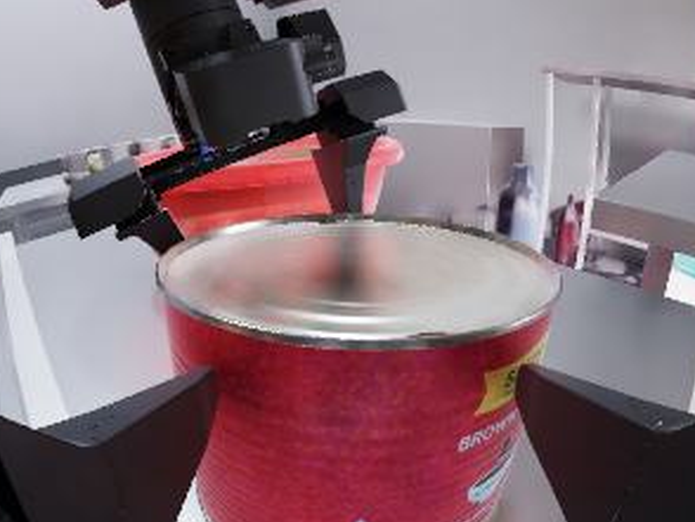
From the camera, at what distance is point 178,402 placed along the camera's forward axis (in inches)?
3.12

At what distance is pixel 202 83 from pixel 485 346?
12.3 cm

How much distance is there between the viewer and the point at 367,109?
21.4 centimetres

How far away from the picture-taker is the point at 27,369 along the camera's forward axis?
24.3 cm

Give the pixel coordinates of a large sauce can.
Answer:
(301, 308)

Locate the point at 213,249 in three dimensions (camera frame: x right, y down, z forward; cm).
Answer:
(-5.8, -0.5, 17.8)

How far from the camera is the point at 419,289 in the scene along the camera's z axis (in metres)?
0.14

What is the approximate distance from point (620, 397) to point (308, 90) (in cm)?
14.3

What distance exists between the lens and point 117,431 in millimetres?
58

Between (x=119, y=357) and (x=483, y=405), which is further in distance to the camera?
(x=119, y=357)

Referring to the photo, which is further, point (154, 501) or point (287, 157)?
point (287, 157)

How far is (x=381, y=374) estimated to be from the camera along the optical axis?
0.313 ft

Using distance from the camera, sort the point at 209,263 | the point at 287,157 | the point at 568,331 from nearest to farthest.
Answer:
the point at 209,263 → the point at 568,331 → the point at 287,157

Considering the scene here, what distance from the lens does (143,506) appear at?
62 mm

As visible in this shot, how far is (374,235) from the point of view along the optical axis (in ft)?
0.68

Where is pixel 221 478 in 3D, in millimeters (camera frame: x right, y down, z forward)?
(-41, 73, 125)

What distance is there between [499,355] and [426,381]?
22mm

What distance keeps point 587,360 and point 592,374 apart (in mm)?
19
